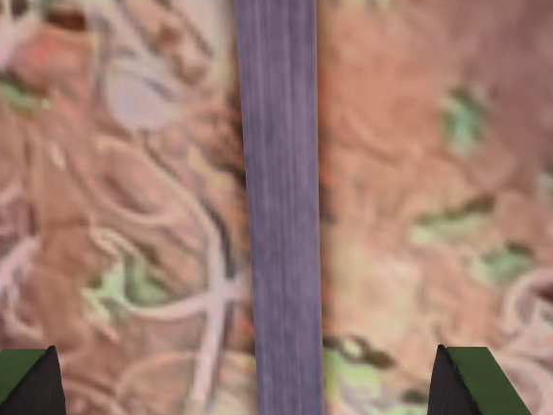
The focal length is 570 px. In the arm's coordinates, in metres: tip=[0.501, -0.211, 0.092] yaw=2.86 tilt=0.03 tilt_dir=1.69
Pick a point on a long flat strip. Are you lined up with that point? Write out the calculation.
Long flat strip: at (281, 261)
Where the gripper would land: (267, 220)
Offset right in the picture ~ 0.005 m
Offset up in the picture ~ -0.016 m
Picture right, in the arm's axes = (cos(yaw), sin(yaw)) = (cos(2.86), sin(2.86)) = (-0.961, 0.278)
Picture up, in the arm's axes = (-sin(yaw), cos(yaw)) = (-0.278, -0.961)
Move = offset right * picture right + offset up * picture up = 0.005 * (-0.961, 0.278) + (-0.016) * (-0.278, -0.961) = (0.000, 0.017) m
Target = tip + move = (0.501, -0.211) + (0.000, 0.017) = (0.501, -0.194) m
Length of the move = sqrt(0.000**2 + 0.017**2) = 0.017 m
Lined up (within 0.02 m)? 0.017 < 0.02, so yes
